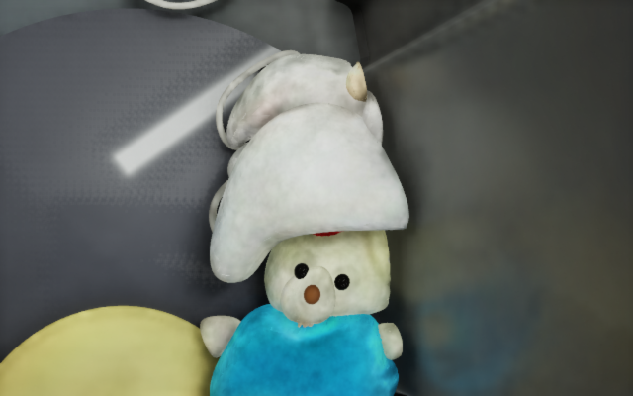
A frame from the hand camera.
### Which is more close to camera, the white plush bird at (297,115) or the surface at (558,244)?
surface at (558,244)

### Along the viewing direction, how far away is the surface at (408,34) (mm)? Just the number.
172

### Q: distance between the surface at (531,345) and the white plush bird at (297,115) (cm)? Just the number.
7.4

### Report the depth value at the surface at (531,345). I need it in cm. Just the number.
12.4

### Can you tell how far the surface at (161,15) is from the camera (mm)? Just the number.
183

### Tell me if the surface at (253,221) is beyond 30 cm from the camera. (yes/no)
No.

